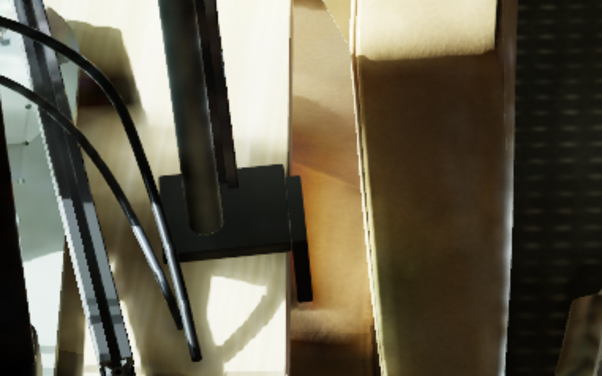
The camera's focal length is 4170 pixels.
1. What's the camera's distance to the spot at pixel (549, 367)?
3.61m
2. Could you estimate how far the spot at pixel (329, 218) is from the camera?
3.04m
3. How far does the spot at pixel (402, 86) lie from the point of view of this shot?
2.80m
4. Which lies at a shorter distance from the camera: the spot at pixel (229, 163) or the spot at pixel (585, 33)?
the spot at pixel (229, 163)
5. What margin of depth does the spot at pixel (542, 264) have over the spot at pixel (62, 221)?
1.15m
